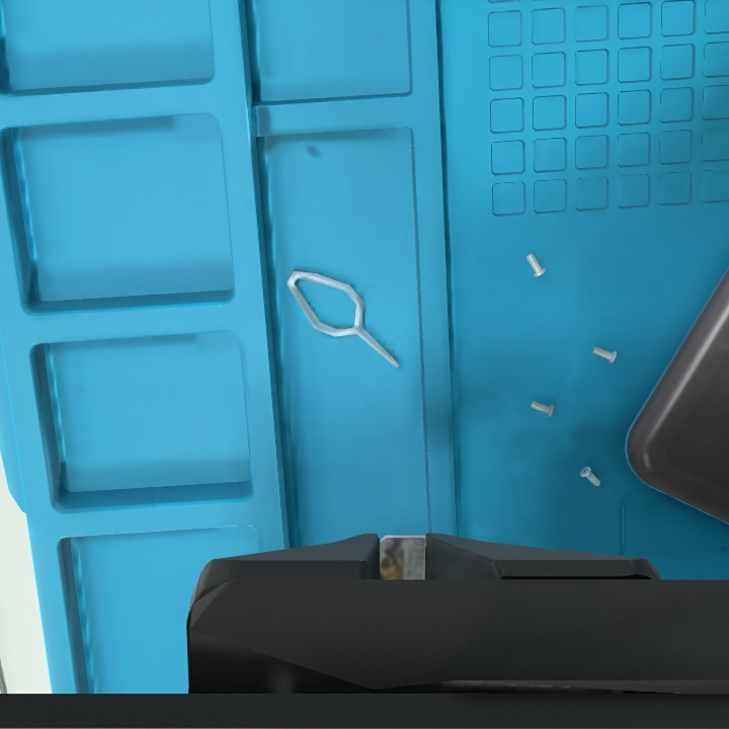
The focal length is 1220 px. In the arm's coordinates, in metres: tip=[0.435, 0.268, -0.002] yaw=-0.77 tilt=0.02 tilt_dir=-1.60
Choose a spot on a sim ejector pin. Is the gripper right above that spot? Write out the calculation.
Sim ejector pin: at (347, 289)
Where the gripper would land: (390, 491)
Gap right in the picture ≈ -0.009 m
Gap up in the picture ≈ 0.044 m
Picture right, in the arm's axes = (cos(yaw), sin(yaw)) = (cos(-0.77), sin(-0.77)) = (0.718, -0.696)
Picture up, in the arm's axes = (-sin(yaw), cos(yaw)) = (0.696, 0.718)
Move = gap right · picture right + gap up · picture up = -0.009 · (0.718, -0.696) + 0.044 · (0.696, 0.718) = (0.024, 0.038) m
Goal = tip + move = (0.435, 0.268) + (0.024, 0.038) = (0.459, 0.306) m
Length of the move = √(0.024² + 0.038²) = 0.045 m
Lined up (within 0.02 m)? 0.045 ≥ 0.02, so no
